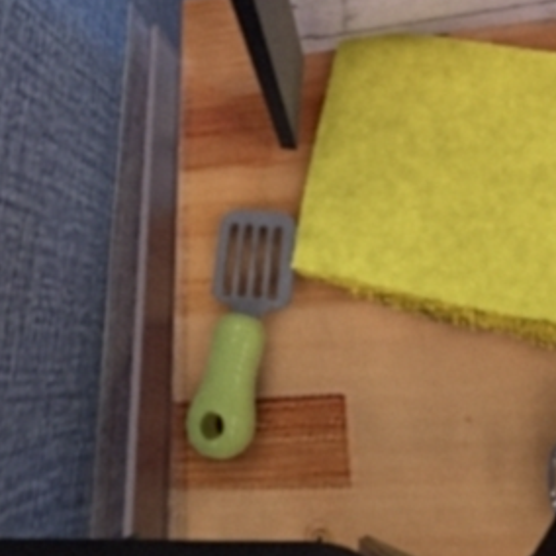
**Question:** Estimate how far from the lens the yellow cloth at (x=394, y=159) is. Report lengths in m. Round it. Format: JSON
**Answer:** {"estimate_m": 0.22}

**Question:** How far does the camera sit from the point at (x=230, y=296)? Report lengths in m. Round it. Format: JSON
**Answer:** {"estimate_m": 0.23}

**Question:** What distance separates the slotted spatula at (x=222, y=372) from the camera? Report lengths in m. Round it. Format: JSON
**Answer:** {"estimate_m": 0.22}

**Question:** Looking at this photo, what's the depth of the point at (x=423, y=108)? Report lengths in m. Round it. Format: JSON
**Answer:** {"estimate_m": 0.22}

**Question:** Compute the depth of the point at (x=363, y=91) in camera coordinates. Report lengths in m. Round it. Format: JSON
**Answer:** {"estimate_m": 0.23}

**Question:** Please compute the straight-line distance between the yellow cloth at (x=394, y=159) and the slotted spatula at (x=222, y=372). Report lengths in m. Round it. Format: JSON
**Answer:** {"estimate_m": 0.10}

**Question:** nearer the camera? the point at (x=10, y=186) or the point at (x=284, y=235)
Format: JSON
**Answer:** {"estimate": "point at (x=10, y=186)"}

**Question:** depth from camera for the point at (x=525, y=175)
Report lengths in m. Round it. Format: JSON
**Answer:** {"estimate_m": 0.21}

